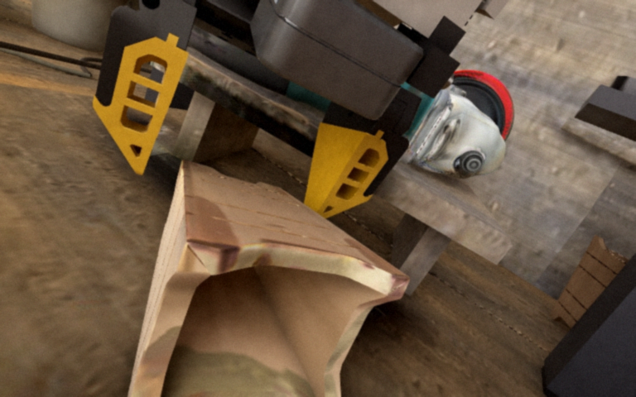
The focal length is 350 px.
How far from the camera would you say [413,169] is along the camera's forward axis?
0.980ft

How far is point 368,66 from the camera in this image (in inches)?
3.70

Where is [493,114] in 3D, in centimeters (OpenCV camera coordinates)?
(17.5, -8.4, 35.4)

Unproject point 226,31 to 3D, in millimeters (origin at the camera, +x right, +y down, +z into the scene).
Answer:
(-45, -82, 173)

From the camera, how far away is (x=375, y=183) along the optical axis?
0.641ft

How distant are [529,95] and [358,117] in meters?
0.451

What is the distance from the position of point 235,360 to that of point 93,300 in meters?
0.066

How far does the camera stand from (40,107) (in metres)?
0.277

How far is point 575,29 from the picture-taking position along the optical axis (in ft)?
1.634

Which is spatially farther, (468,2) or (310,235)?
(310,235)

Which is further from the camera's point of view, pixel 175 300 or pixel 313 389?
pixel 313 389

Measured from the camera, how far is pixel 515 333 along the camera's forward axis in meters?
0.332

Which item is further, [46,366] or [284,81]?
[284,81]

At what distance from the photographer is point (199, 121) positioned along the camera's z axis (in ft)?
0.984

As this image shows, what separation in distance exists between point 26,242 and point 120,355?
0.240 ft

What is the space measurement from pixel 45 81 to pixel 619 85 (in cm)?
52.1

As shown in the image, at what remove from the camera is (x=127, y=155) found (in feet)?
0.504

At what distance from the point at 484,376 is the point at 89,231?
26.5 cm

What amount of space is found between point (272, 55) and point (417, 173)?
0.742 feet

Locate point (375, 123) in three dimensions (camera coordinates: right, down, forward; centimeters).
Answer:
(2.8, -3.7, 17.3)

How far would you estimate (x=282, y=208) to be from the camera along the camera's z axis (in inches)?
6.55

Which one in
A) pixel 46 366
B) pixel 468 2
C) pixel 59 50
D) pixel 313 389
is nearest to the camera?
pixel 468 2

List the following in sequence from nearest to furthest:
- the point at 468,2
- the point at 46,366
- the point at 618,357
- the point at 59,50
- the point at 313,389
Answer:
1. the point at 468,2
2. the point at 46,366
3. the point at 313,389
4. the point at 618,357
5. the point at 59,50
